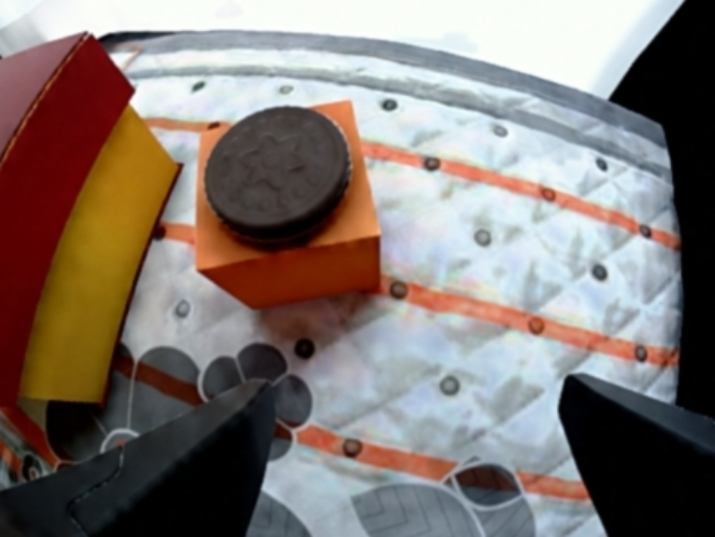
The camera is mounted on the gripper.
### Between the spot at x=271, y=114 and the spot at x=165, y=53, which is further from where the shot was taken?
I'd go with the spot at x=165, y=53.

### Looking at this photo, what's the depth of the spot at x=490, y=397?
Somewhere near 146 mm.

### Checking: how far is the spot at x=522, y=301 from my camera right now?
That's 157 mm.

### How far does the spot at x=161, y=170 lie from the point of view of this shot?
174 mm or so.

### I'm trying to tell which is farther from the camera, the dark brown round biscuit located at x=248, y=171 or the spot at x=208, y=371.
The spot at x=208, y=371 is more distant.

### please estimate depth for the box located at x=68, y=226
It's about 119 mm away.

